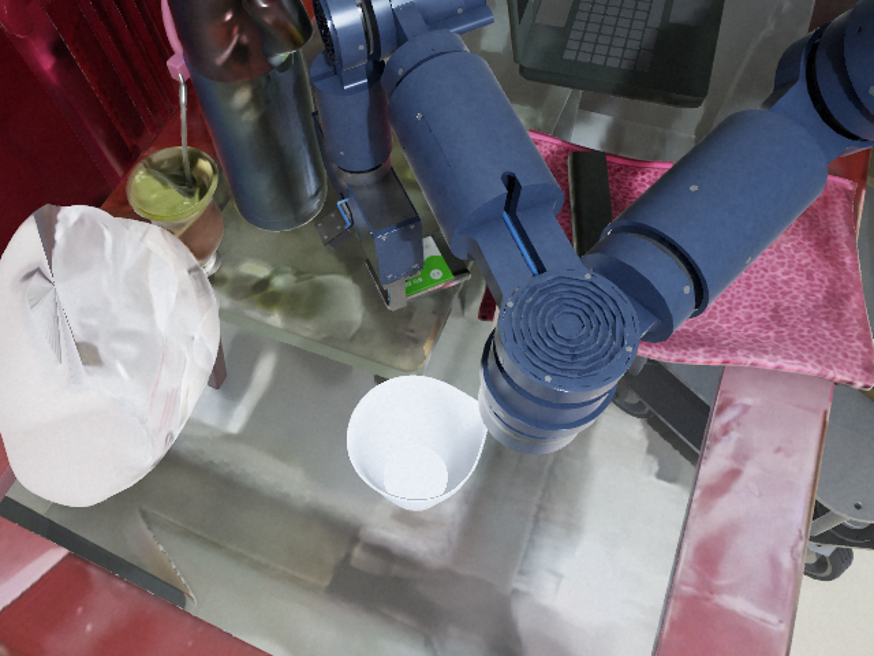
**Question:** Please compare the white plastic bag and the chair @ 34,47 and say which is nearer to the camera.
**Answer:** white plastic bag

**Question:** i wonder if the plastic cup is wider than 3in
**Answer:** Yep.

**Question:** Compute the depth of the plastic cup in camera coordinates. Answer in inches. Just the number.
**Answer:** 27.4

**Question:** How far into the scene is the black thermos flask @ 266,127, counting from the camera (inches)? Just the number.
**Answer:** 27.7

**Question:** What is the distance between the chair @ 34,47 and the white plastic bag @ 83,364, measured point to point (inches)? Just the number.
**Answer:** 19.2

